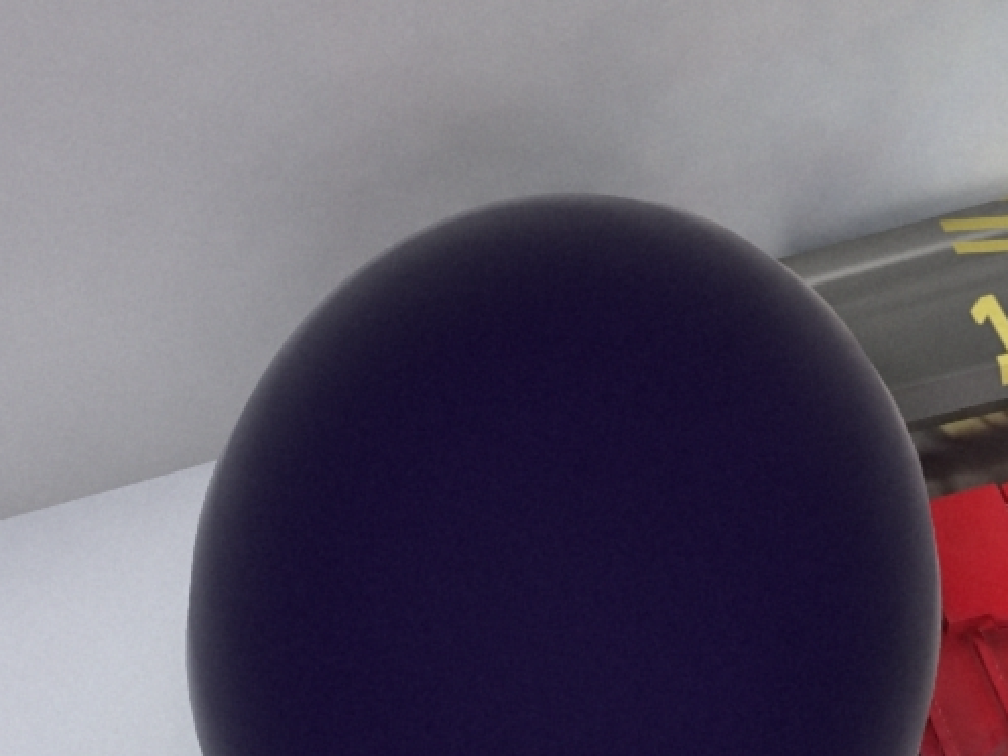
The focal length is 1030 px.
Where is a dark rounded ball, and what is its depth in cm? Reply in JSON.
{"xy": [500, 466], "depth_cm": 24.0}
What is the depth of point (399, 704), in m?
0.230
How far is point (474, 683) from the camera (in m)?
0.226
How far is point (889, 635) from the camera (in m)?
0.259
